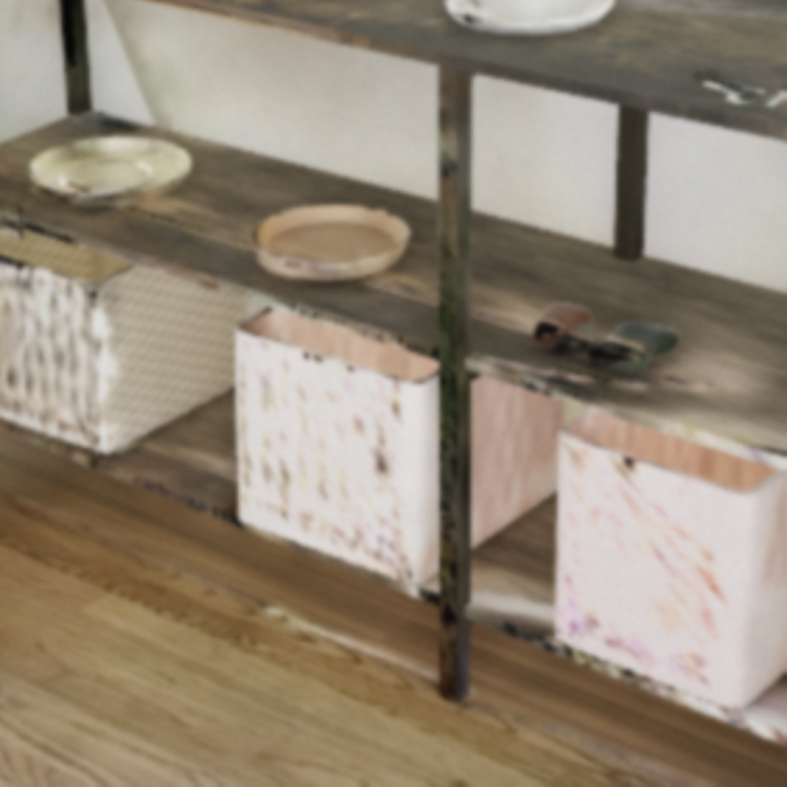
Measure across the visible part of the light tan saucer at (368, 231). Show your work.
Actual size ≈ 17.6 cm
Edges: (252, 242), (408, 242)
Size in the image = 408 − 252 = 156 px
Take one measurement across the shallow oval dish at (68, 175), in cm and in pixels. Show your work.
Actual size ≈ 19.9 cm
Edges: (28, 172), (186, 172)
Size in the image = 186 − 28 = 158 px
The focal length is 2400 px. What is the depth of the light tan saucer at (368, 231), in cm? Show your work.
Distance from the camera = focal length × actual size / size in the image = 2400 × 17.6 / 156 = 270.8 cm
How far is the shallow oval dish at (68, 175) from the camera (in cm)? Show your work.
Distance from the camera = focal length × actual size / size in the image = 2400 × 19.9 / 158 = 302.3 cm
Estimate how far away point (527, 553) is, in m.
2.712
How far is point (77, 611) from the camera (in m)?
2.896
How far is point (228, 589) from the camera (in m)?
2.919
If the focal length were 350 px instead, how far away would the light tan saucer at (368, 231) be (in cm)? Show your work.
Distance from the camera = focal length × actual size / size in the image = 350 × 17.6 / 156 = 39.5 cm
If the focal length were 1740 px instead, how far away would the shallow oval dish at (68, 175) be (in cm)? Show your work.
Distance from the camera = focal length × actual size / size in the image = 1740 × 19.9 / 158 = 219.2 cm
